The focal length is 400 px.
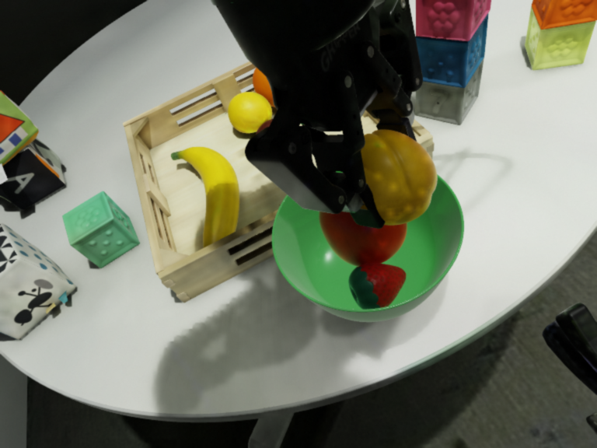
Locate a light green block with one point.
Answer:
(570, 42)

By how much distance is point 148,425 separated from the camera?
1117 millimetres

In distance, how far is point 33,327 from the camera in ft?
1.49

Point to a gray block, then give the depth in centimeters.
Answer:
[444,110], 46.7 centimeters

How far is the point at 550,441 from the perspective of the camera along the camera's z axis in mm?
872

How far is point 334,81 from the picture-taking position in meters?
0.20

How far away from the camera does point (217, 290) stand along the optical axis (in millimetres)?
421

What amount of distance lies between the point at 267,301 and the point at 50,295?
0.816 ft

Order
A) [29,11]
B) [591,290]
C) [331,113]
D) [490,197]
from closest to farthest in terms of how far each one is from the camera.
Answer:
[331,113] → [490,197] → [29,11] → [591,290]

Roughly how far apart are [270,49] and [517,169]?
1.094 ft

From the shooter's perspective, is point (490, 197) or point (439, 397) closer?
point (490, 197)

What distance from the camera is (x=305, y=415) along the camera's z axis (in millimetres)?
1028

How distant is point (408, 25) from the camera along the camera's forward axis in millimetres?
243

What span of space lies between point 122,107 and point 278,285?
0.48m

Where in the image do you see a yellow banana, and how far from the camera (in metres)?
(223, 175), 0.468 metres

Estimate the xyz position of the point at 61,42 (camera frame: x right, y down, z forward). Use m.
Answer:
(-0.584, -0.448, 0.995)

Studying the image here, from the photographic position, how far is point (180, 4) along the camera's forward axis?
883 millimetres

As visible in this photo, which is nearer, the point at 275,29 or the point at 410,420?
the point at 275,29

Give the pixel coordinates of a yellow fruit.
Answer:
[404,197]

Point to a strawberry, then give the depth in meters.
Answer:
[379,289], 0.326 meters

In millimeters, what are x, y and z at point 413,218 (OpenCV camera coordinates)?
(75, -4, 262)

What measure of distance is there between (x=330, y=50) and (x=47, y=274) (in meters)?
0.40
